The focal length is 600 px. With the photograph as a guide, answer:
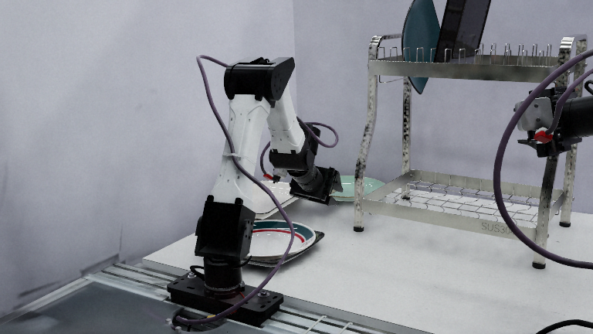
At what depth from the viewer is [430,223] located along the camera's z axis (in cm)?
123.2

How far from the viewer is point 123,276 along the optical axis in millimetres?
1146

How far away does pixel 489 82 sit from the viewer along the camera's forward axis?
1.52 metres

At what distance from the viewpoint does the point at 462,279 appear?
109.3 cm

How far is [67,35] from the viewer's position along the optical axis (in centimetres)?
105.1

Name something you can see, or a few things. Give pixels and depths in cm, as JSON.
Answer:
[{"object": "silver metal dish rack", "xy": [482, 66], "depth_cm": 113.0}]

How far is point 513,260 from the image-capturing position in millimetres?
1174

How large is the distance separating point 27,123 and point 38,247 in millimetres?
214

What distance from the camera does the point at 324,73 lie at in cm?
175.1

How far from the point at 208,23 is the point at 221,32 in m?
0.06

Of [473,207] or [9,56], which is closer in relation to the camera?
[9,56]

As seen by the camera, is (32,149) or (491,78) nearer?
(32,149)

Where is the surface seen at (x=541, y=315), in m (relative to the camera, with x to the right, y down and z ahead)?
(0.390, 0.235, 0.962)

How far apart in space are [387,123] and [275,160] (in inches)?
20.80

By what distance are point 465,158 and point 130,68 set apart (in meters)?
0.89

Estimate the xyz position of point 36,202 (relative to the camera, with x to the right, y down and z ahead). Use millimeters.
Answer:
(-442, 61, 1028)

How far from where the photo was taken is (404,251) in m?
1.22

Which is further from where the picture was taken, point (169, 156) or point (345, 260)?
point (169, 156)
